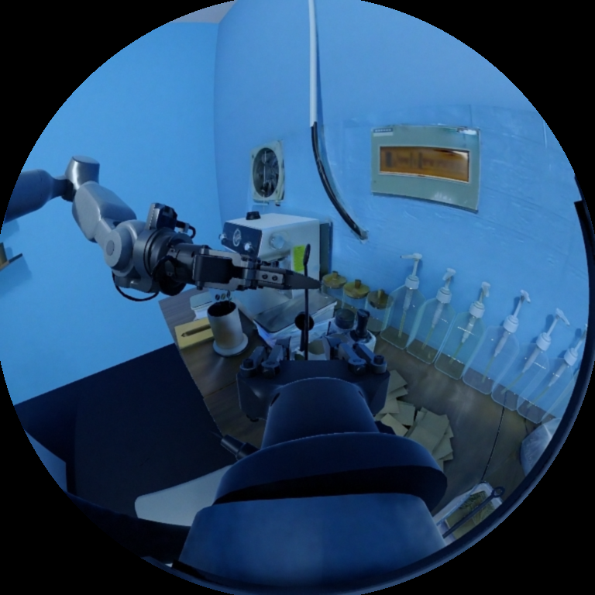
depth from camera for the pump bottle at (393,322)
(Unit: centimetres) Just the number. 55.6
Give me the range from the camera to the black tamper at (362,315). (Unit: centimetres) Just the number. 49.9
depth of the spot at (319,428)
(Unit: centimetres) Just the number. 5.4
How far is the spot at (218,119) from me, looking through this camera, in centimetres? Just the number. 106.6
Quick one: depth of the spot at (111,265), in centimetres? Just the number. 21.1
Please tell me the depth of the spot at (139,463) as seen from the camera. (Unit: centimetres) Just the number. 70.2
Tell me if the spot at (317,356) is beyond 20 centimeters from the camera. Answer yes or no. yes
